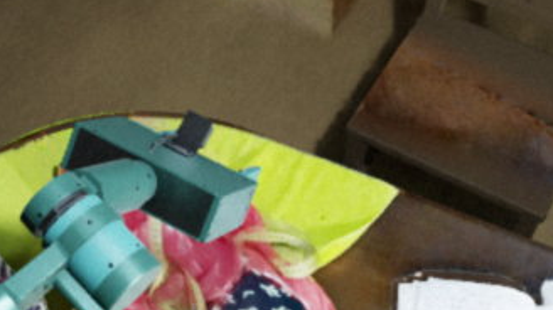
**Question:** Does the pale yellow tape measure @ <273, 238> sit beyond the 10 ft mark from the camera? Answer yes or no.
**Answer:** no

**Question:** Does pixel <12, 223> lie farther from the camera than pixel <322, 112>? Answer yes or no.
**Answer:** no

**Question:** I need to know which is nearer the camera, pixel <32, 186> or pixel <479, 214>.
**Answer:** pixel <32, 186>

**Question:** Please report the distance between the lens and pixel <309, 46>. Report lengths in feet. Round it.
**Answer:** approximately 9 ft

